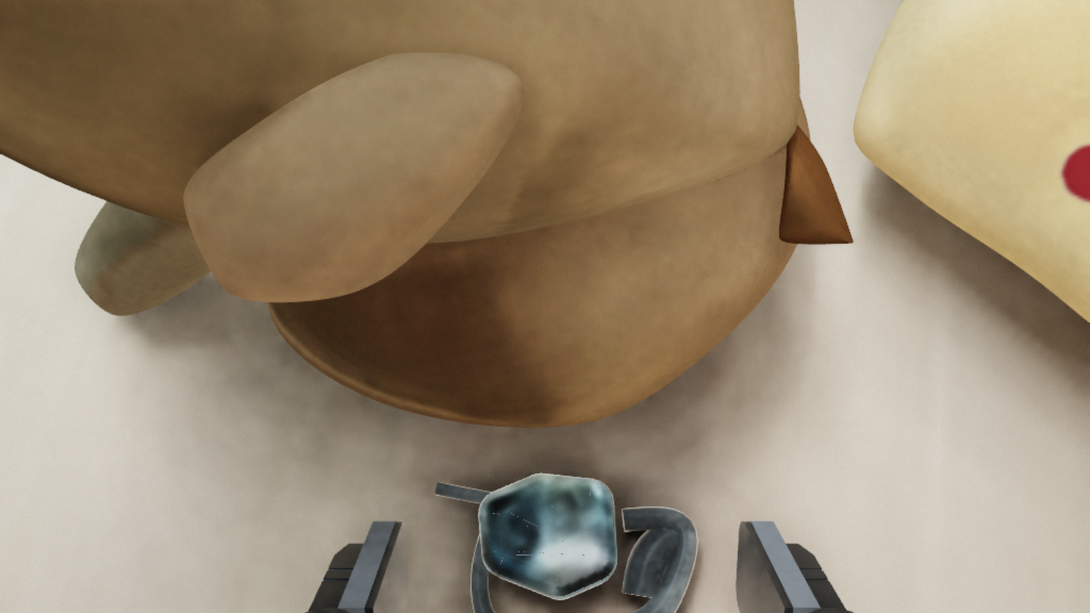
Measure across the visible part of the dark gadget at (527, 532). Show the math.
True size ≈ 2.7 cm
Edges: (523, 478), (532, 590)
Size in pixels = √((532 − 523)² + (590 − 478)²) = 112 px
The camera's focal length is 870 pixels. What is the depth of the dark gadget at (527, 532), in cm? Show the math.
Distance from the camera = focal length × true size ÷ size in pixels = 870 × 2.7 ÷ 112 = 21.0 cm
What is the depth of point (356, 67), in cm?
12.5
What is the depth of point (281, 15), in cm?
12.0
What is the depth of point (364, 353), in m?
0.173
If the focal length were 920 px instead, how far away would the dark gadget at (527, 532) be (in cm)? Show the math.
Distance from the camera = focal length × true size ÷ size in pixels = 920 × 2.7 ÷ 112 = 22.2 cm
